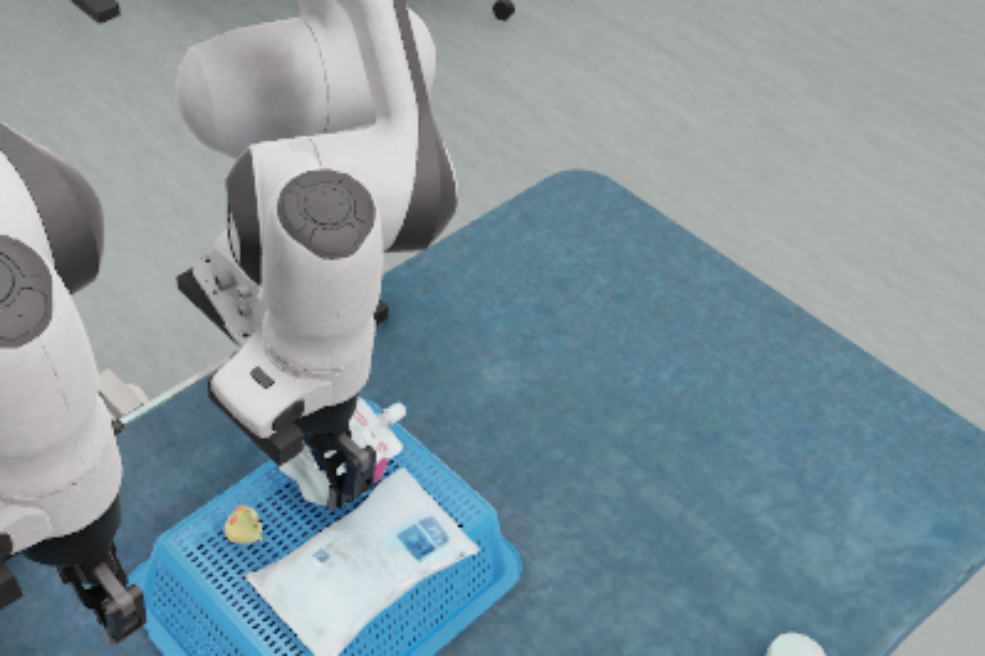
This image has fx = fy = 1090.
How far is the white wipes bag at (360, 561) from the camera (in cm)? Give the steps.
Physical span ≈ 9.4 cm
Edges: (333, 525), (393, 603)
Span in pixels = √((393 - 333)² + (603 - 525)²) = 98 px
Depth = focal length · physical span / span in pixels = 1090 · 9.4 / 98 = 104.6 cm
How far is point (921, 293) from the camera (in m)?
2.45
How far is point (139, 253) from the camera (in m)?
2.44
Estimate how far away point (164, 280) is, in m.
2.39
